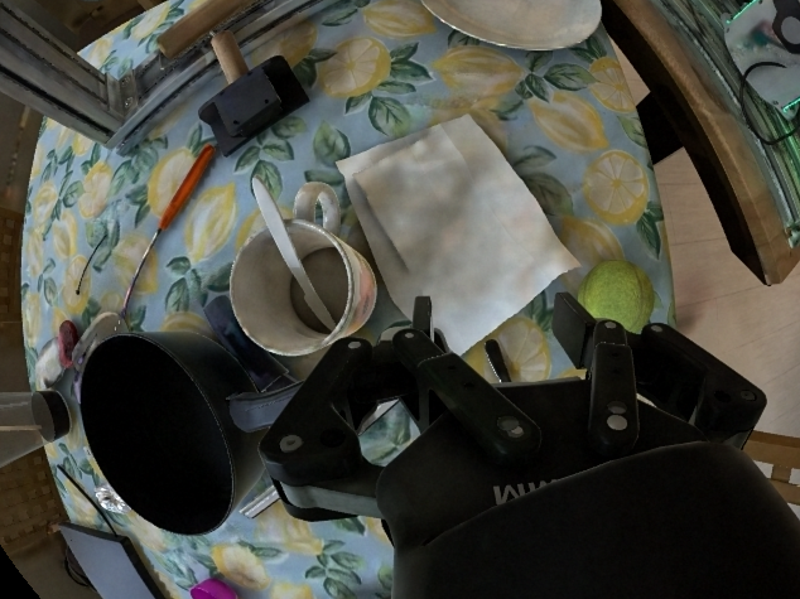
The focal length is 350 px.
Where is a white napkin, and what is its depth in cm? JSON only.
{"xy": [422, 221], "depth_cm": 29.1}
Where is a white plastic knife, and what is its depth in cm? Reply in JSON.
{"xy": [314, 304], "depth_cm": 25.6}
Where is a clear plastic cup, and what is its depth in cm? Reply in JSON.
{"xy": [57, 404], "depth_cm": 25.8}
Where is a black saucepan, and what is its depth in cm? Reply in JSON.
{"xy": [181, 478], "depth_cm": 26.6}
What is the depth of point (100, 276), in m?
0.295
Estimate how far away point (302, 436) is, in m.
0.071
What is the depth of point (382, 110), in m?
0.314
